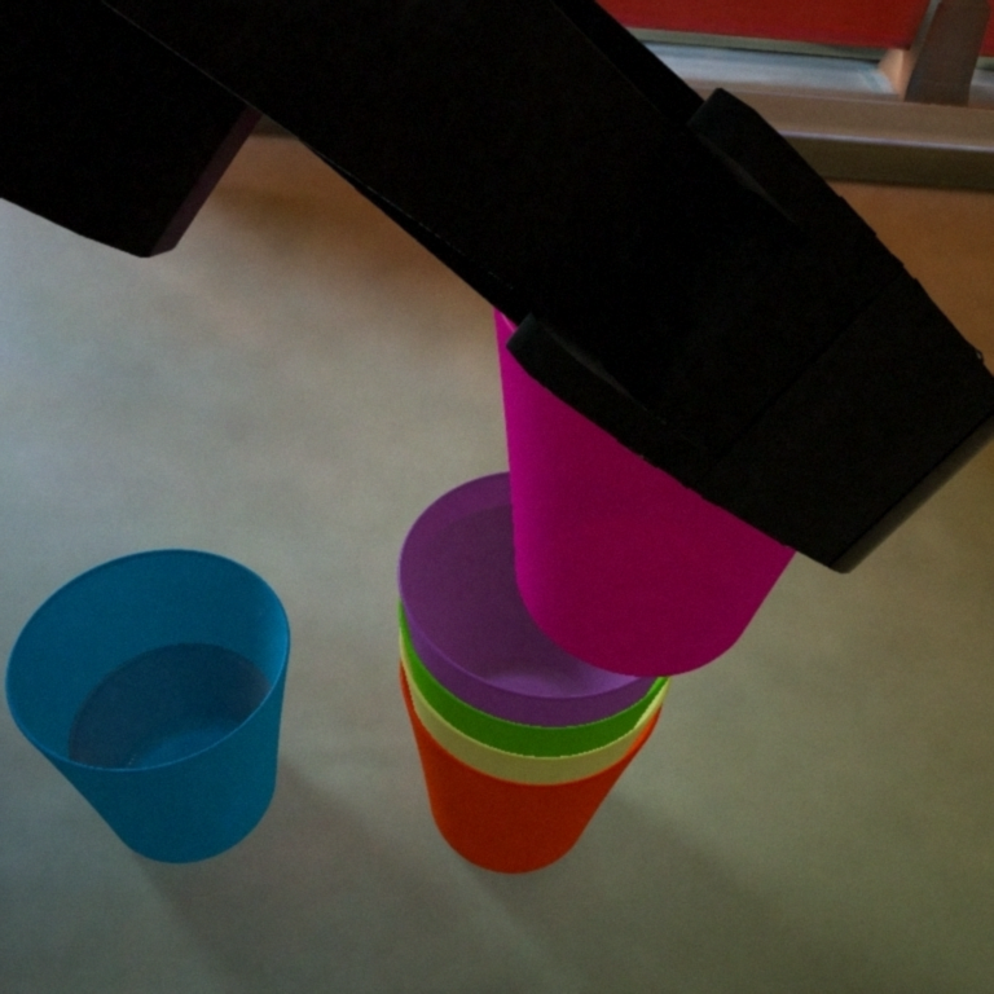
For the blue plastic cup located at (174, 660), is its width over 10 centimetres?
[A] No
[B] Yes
A

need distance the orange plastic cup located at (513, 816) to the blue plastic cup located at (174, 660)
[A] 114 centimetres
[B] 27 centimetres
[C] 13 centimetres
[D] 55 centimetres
C

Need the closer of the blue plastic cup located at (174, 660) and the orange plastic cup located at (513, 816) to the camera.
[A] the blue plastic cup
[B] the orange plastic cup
B

